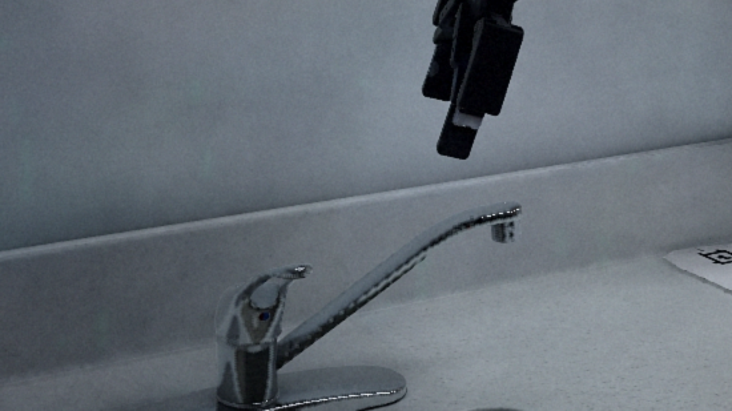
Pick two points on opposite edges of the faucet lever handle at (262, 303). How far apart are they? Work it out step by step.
Real span ≈ 4.1 cm
Opposite edges: (230, 287), (283, 314)
Apparent span = √((283 − 230)² + (314 − 287)²) = 59 px
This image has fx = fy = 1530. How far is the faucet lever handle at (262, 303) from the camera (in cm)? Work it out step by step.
Depth = focal length × real span ÷ apparent span = 1530 × 4.1 ÷ 59 = 106.3 cm
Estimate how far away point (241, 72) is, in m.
1.20
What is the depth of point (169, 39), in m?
1.16
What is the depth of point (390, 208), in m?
1.29
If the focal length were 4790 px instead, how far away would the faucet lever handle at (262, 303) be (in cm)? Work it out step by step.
Depth = focal length × real span ÷ apparent span = 4790 × 4.1 ÷ 59 = 332.9 cm
